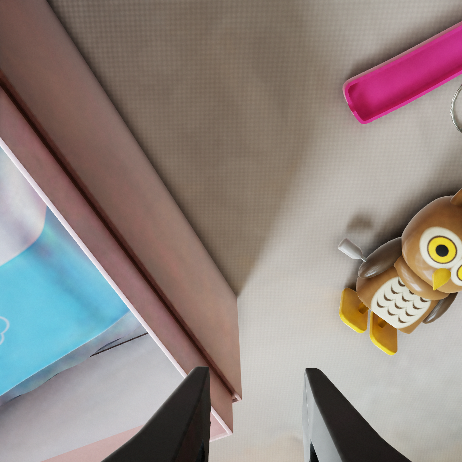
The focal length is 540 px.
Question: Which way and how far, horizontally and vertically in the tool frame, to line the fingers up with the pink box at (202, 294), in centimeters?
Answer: Aligning the claw with the pink box at (202, 294) in the end effector's frame takes 1.8 centimeters left and 2.2 centimeters down.

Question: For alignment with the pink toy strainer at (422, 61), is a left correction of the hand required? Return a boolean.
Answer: false

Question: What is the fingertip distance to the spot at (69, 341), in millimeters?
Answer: About 96 millimeters from the spot at (69, 341).

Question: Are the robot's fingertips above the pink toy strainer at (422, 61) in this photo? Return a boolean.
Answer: False.

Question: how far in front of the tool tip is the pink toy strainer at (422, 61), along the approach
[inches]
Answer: The pink toy strainer at (422, 61) is 3.8 inches ahead.

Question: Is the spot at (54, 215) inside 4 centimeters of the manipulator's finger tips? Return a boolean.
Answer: false

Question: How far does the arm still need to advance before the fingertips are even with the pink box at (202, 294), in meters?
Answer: 0.073 meters.

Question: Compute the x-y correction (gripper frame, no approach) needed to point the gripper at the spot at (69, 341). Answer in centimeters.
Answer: The alignment correction needed for the spot at (69, 341) in the tool frame is 6.4 centimeters left and 3.5 centimeters down.

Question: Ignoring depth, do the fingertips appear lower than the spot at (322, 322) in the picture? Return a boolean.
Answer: True.

